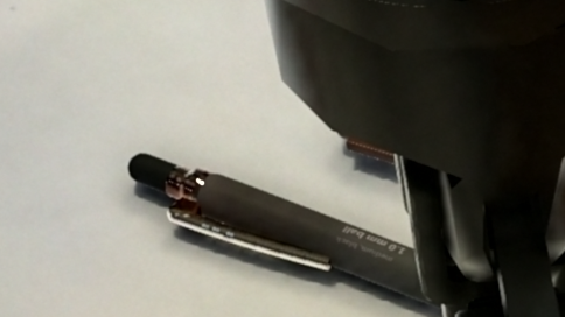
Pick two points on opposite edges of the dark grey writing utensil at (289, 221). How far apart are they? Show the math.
Actual span ≈ 1.4 cm
Endpoints: (278, 256), (296, 202)
Apparent span = √((296 − 278)² + (256 − 202)²) = 57 px
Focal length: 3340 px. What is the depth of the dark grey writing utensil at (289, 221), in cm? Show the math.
Distance = focal length × actual span ÷ apparent span = 3340 × 1.4 ÷ 57 = 82.0 cm
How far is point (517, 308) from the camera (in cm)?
60.5
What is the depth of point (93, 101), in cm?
82.3
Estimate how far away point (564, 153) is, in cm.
59.2
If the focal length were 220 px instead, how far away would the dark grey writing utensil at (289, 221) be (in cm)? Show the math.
Distance = focal length × actual span ÷ apparent span = 220 × 1.4 ÷ 57 = 5.4 cm
